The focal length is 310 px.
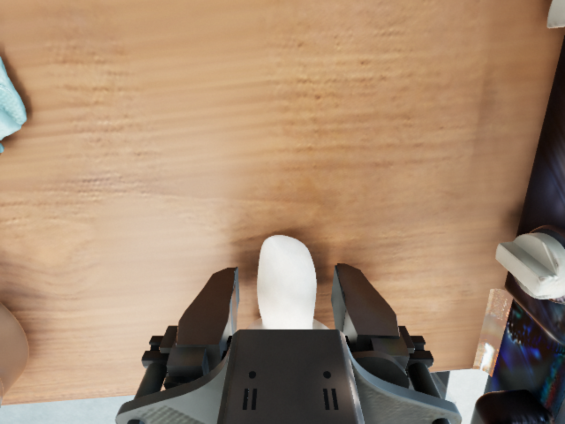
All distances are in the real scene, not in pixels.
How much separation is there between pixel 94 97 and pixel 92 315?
0.117 meters

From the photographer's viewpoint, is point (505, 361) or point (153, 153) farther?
point (505, 361)

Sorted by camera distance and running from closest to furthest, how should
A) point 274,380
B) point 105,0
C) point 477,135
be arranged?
point 274,380 → point 105,0 → point 477,135

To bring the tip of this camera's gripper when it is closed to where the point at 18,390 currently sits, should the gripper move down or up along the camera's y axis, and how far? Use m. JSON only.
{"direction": "down", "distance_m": 0.078}

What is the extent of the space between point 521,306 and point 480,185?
6.7 cm

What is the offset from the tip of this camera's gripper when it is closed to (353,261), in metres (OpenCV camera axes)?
(0.034, -0.010, 0.005)

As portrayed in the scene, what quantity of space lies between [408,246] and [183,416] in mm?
118

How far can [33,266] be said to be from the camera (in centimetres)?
15.6

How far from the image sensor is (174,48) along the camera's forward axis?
0.116 metres

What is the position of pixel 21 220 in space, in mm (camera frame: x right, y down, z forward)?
(-122, 4, 146)

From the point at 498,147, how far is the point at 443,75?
1.60 inches

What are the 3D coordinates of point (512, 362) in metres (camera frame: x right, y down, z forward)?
(0.124, 0.081, 0.167)

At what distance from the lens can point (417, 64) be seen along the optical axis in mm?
118

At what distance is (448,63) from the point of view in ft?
0.387

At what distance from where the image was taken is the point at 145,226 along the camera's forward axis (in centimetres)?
14.7

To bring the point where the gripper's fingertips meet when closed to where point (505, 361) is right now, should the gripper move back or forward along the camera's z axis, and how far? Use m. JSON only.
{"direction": "forward", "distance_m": 0.021}

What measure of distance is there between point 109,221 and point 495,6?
179 millimetres

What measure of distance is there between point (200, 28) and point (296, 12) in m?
0.035

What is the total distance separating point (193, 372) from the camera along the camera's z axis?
9.9 centimetres

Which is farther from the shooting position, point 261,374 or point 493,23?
point 493,23

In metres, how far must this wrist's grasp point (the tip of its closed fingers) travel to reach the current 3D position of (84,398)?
0.163

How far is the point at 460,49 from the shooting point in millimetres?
116

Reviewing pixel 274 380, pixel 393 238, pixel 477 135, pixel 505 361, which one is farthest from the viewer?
pixel 505 361

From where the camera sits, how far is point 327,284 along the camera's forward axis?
16.2cm

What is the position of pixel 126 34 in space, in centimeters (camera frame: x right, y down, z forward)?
(-5.7, -6.5, 11.4)

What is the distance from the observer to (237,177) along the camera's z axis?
137 mm
